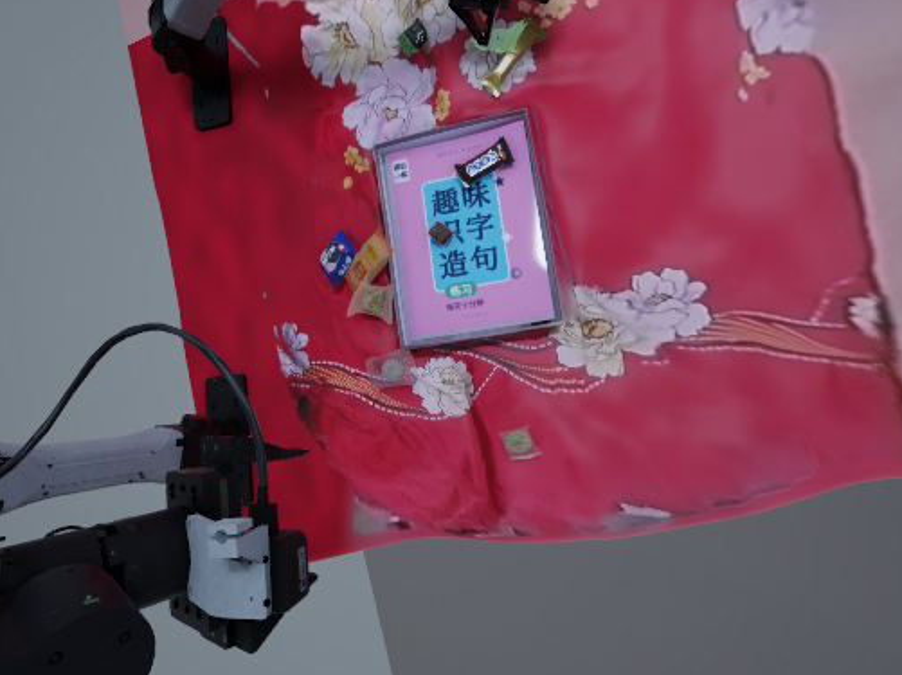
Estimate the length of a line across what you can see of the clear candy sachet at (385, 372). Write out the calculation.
Actual size ≈ 7.3 cm
Opposite edges: (369, 378), (415, 363)
Size in pixels = √((415 - 369)² + (378 - 363)²) = 48 px
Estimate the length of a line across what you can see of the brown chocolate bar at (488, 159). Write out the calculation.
Actual size ≈ 8.1 cm
Opposite edges: (459, 177), (509, 148)
Size in pixels = √((509 - 459)² + (177 - 148)²) = 58 px
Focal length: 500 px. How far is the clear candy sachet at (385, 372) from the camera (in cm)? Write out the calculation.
Depth = focal length × actual size / size in pixels = 500 × 7.3 / 48 = 76.0 cm
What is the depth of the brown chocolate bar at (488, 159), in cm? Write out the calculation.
Depth = focal length × actual size / size in pixels = 500 × 8.1 / 58 = 69.8 cm
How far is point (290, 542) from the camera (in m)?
0.301
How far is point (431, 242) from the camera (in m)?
0.738
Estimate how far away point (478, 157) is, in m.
0.716
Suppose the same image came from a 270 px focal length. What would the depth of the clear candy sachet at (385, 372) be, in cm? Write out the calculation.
Depth = focal length × actual size / size in pixels = 270 × 7.3 / 48 = 41.1 cm
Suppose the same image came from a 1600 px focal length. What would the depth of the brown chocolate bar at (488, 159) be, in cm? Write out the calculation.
Depth = focal length × actual size / size in pixels = 1600 × 8.1 / 58 = 223.4 cm
